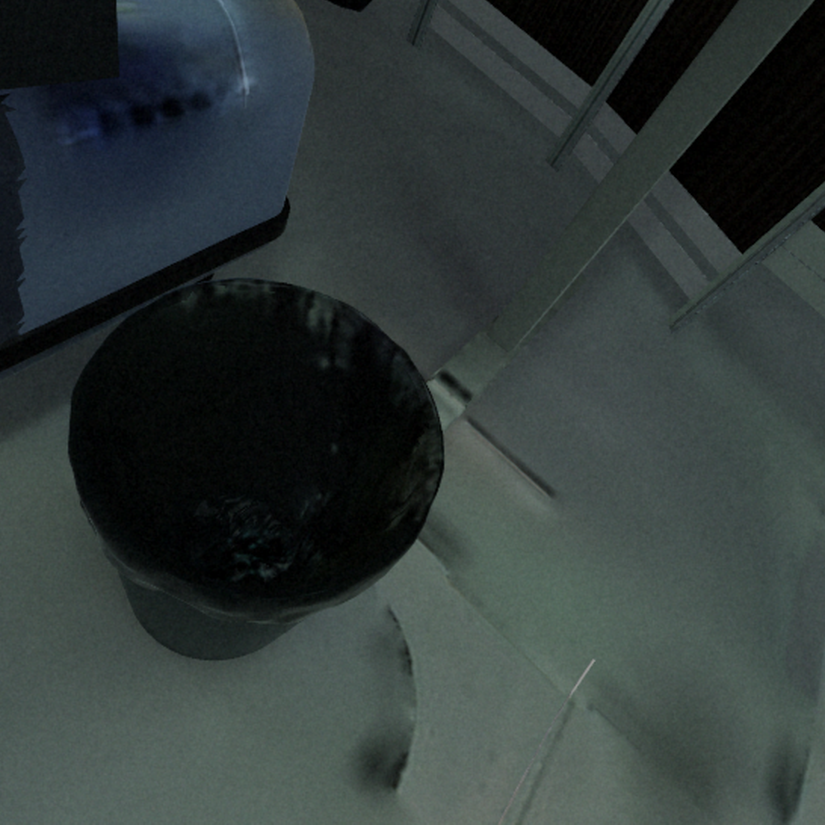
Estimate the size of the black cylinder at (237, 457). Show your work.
Real size: about 23.4 cm
Opposite edges: (95, 535), (412, 362)
Size in pixels = sqrt((412 - 95)^2 + (535 - 362)^2) = 361 px
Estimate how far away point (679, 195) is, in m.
1.104
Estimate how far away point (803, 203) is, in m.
0.921
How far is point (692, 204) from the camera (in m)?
1.084
